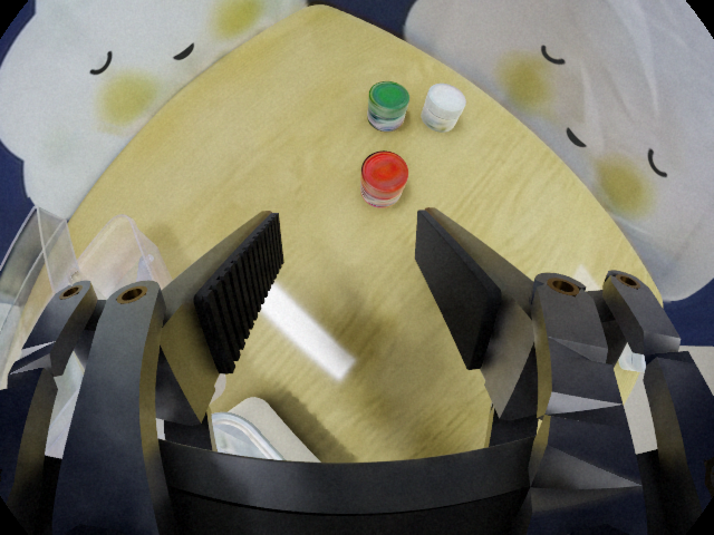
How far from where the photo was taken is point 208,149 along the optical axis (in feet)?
0.757

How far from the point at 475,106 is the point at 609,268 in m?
0.216

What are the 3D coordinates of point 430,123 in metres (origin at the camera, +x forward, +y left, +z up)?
(0.230, -0.064, 0.127)

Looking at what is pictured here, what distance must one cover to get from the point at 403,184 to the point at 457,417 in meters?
0.181

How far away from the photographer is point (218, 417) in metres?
0.132

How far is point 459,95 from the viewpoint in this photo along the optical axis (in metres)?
0.208

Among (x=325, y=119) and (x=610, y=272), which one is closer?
(x=610, y=272)

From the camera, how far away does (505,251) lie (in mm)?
221

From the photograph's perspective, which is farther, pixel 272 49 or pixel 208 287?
pixel 272 49

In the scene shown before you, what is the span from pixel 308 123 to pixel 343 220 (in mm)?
99

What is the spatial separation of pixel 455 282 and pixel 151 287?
6.4cm

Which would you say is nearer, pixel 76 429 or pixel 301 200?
pixel 76 429

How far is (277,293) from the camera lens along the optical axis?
21.2 cm

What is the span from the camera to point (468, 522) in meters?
0.015

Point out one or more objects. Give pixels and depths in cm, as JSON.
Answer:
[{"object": "green capped paint jar", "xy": [383, 126], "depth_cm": 22.7}, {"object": "red capped paint jar", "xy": [382, 204], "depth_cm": 21.5}, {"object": "white capped paint jar", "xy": [444, 124], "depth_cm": 22.4}]

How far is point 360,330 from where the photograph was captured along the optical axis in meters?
0.209

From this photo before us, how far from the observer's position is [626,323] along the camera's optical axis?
3.2 centimetres

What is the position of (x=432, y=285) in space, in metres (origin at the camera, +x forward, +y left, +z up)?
(0.088, -0.023, -0.006)
